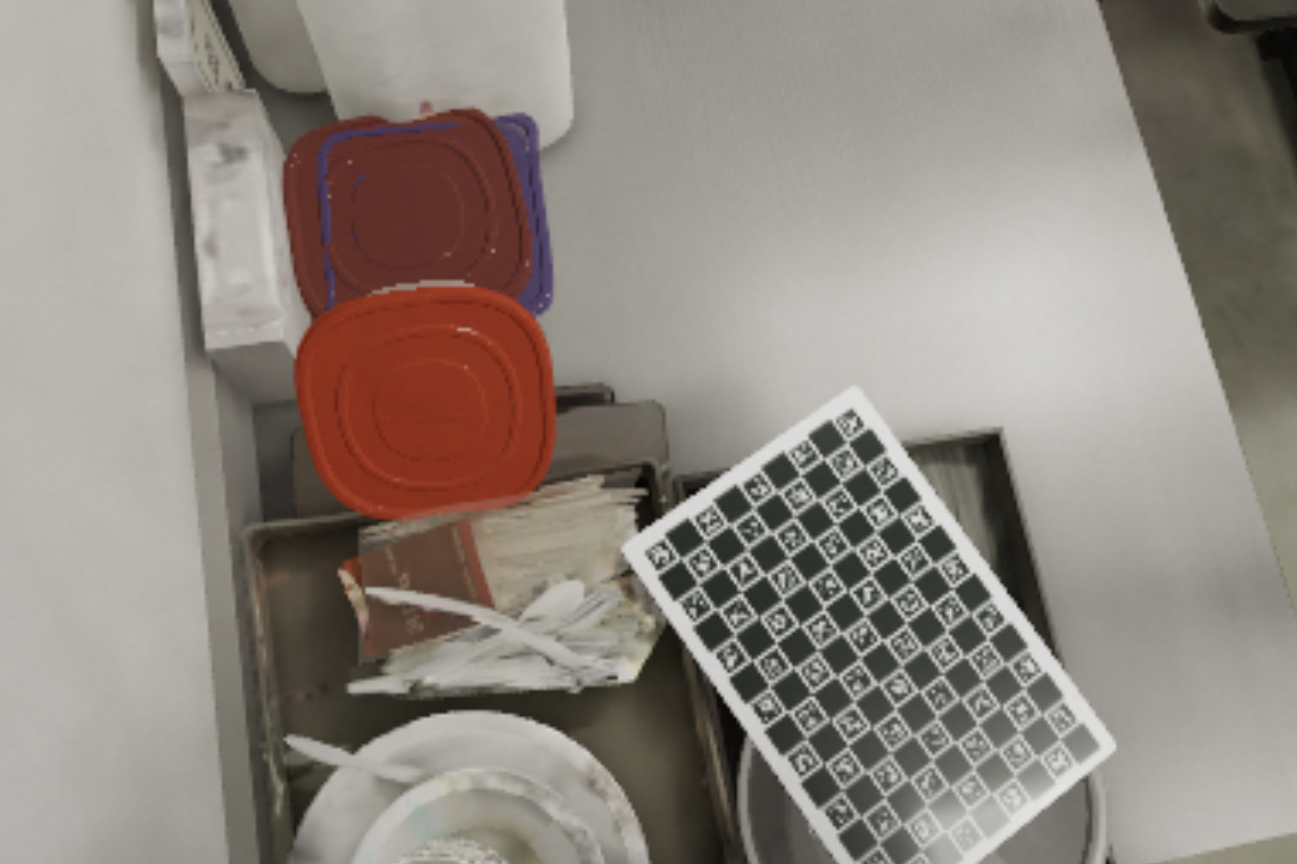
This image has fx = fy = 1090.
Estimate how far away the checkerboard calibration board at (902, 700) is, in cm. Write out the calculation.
Actual size ≈ 29.9 cm
Endpoints: (736, 468), (1003, 841)
Size in pixels = √((1003 - 736)² + (841 - 468)²) = 459 px
Depth = focal length · actual size / size in pixels = 1090 · 29.9 / 459 = 71.0 cm
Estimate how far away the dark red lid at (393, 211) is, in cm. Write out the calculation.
Actual size ≈ 16.8 cm
Endpoints: (287, 224), (521, 196)
Size in pixels = √((521 - 287)² + (224 - 196)²) = 236 px
Depth = focal length · actual size / size in pixels = 1090 · 16.8 / 236 = 77.6 cm
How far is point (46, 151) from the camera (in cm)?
54.2
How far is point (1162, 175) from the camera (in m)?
2.022
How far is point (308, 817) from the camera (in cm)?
67.6
